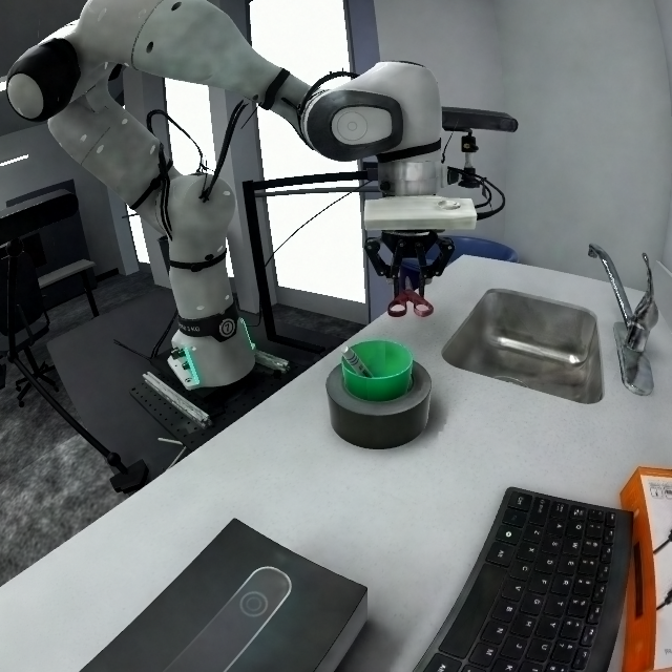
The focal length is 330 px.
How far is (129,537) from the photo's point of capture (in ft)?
0.79

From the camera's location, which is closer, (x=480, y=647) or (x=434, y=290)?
(x=480, y=647)

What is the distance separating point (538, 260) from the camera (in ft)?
3.92

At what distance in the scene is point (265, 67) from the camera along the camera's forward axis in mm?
337

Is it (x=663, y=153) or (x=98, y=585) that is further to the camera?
(x=663, y=153)

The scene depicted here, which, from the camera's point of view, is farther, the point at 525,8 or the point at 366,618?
the point at 525,8

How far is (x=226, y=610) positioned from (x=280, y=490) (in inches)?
6.53

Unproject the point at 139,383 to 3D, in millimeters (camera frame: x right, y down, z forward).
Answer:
(-471, 114, 699)

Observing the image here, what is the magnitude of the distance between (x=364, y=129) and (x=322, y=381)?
32.7cm

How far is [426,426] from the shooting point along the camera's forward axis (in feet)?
1.20

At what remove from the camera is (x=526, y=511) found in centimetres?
23.4

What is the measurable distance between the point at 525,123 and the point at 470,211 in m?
1.18

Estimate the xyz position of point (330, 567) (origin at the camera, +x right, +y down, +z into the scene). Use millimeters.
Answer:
(-5, 188, 226)

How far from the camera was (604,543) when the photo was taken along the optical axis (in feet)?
0.57

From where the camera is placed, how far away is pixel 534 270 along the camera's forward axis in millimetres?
840

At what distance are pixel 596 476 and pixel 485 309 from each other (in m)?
0.55

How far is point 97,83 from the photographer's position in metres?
0.28
